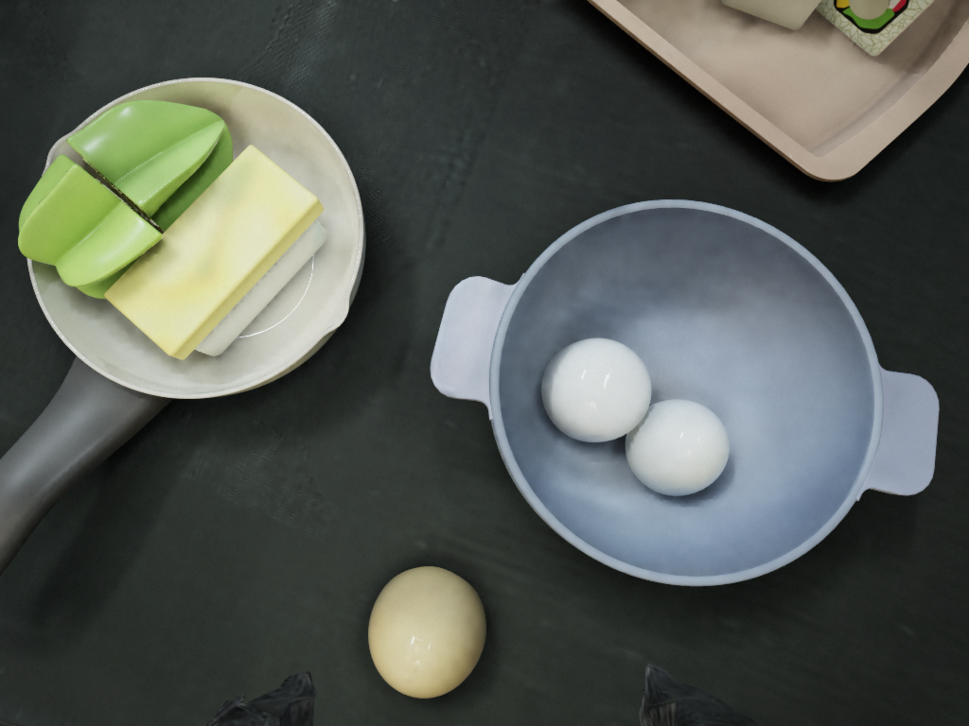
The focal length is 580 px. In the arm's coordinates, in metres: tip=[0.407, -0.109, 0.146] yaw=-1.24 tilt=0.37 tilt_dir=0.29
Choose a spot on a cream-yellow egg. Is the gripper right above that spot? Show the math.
Cream-yellow egg: pixel (419, 653)
Going straight down, the gripper lands at: (477, 572)
Gap right in the image ≈ -0.018 m
Gap up in the image ≈ -0.017 m
Image right, in the arm's axes = (cos(yaw), sin(yaw)) = (cos(-1.24), sin(-1.24)) = (0.325, -0.946)
Image up, in the arm's axes = (-sin(yaw), cos(yaw)) = (0.946, 0.325)
Move = gap right × image right + gap up × image up = -0.018 × (0.325, -0.946) + (-0.017) × (0.946, 0.325) = (-0.022, 0.012) m
New position = tip + move = (0.407, -0.109) + (-0.022, 0.012) = (0.385, -0.097) m
Distance to move = √((-0.022)² + 0.012²) = 0.025 m
Lined up (within 0.02 m)? 0.025 ≥ 0.02, so no
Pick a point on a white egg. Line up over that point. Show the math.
White egg: pixel (678, 455)
Going straight down, the gripper lands at: (477, 572)
Gap right in the image ≈ 0.067 m
Gap up in the image ≈ 0.045 m
Image right, in the arm's axes = (cos(yaw), sin(yaw)) = (cos(-1.24), sin(-1.24)) = (0.325, -0.946)
Image up, in the arm's axes = (-sin(yaw), cos(yaw)) = (0.946, 0.325)
Move = gap right × image right + gap up × image up = 0.067 × (0.325, -0.946) + 0.045 × (0.946, 0.325) = (0.064, -0.049) m
New position = tip + move = (0.407, -0.109) + (0.064, -0.049) = (0.471, -0.158) m
Distance to move = √(0.064² + (-0.049)²) = 0.081 m
Lined up before the move (within 0.02 m)? 0.081 ≥ 0.02, so no
